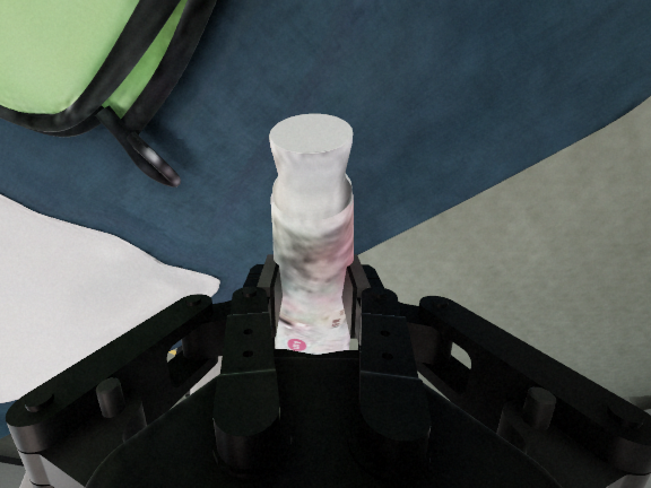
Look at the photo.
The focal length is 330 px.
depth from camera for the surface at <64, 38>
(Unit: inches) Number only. 4.8
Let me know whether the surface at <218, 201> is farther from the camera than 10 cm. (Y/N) Y.
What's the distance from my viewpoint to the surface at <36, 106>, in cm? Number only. 14.1
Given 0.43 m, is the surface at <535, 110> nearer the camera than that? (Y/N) Y.
